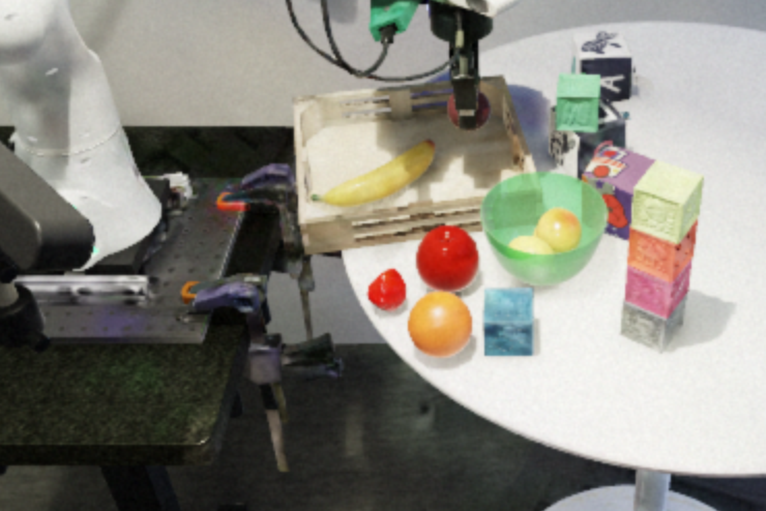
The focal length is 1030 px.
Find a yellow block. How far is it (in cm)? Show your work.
Location: (665, 199)
Edges: (655, 235), (677, 167)
Span in pixels = sqrt((677 - 655)^2 + (235 - 167)^2) = 71 px
True span: about 7.3 cm
Distance = focal length * true span / span in pixels = 1030 * 7.3 / 71 = 105.9 cm
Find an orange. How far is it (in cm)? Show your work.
Location: (448, 323)
Edges: (439, 291), (439, 357)
Span in pixels = 357 - 291 = 66 px
True span: about 7.1 cm
Distance = focal length * true span / span in pixels = 1030 * 7.1 / 66 = 110.8 cm
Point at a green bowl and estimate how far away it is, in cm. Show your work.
Location: (524, 197)
Edges: (482, 228), (604, 228)
Span in pixels = 604 - 482 = 122 px
True span: about 14.4 cm
Distance = focal length * true span / span in pixels = 1030 * 14.4 / 122 = 121.6 cm
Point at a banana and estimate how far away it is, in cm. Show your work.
Location: (348, 191)
Edges: (330, 204), (434, 154)
Span in pixels = sqrt((434 - 330)^2 + (204 - 154)^2) = 115 px
True span: about 16.0 cm
Distance = focal length * true span / span in pixels = 1030 * 16.0 / 115 = 143.3 cm
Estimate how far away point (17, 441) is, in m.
1.10
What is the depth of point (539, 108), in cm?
151.7
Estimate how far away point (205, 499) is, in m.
2.28
